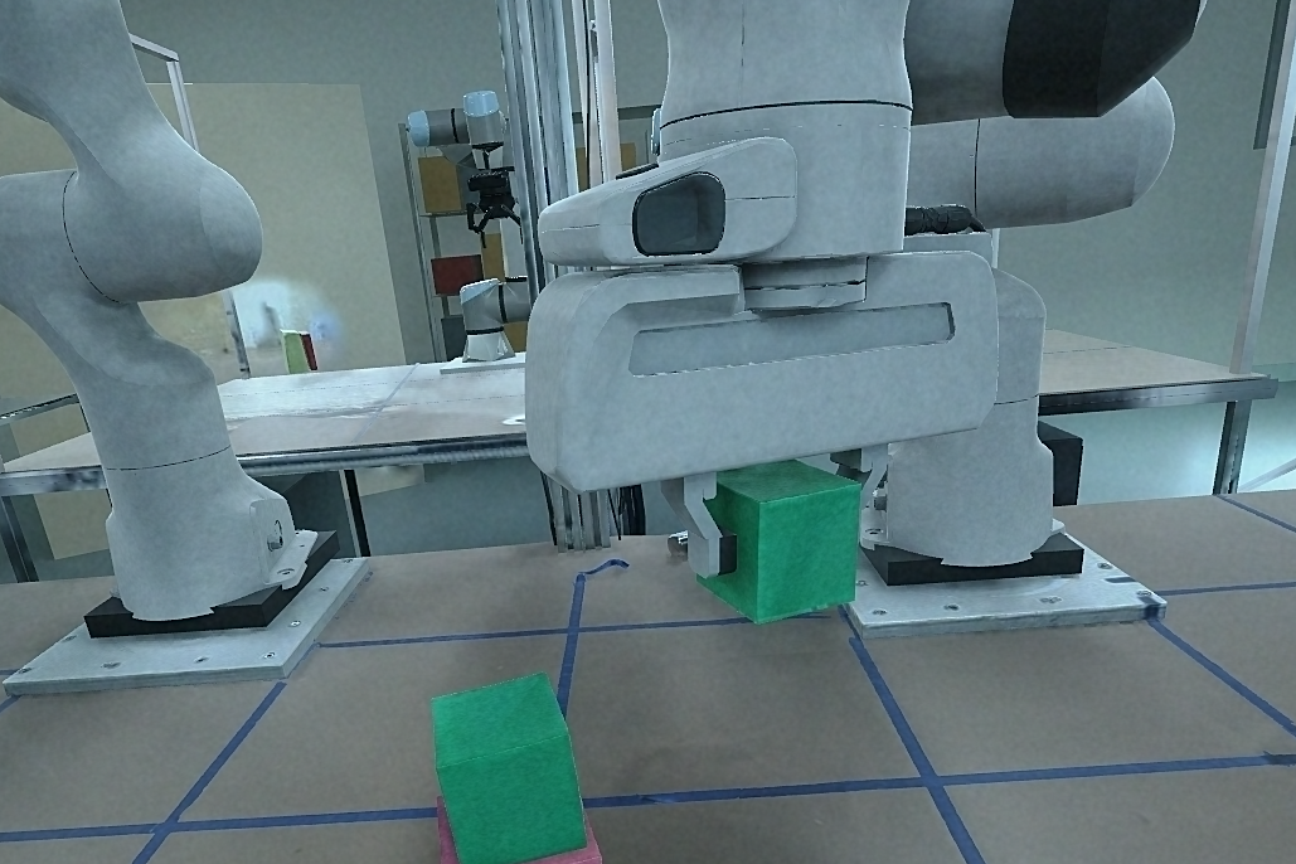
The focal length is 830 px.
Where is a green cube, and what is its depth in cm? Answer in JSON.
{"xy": [524, 738], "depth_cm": 29.4}
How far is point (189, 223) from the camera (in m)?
0.665
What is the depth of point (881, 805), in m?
0.496
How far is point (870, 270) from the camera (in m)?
0.310
